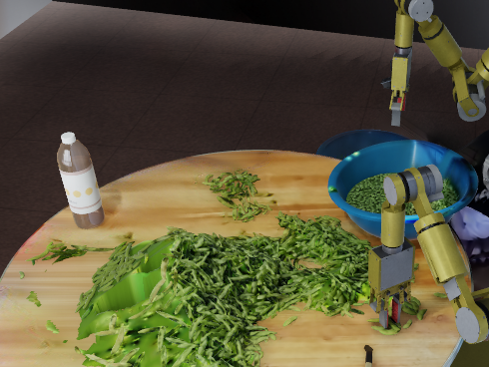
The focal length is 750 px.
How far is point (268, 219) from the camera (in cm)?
204.1
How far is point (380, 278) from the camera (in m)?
1.568
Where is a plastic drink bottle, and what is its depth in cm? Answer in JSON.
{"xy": [82, 191], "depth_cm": 194.0}
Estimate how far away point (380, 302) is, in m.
1.616
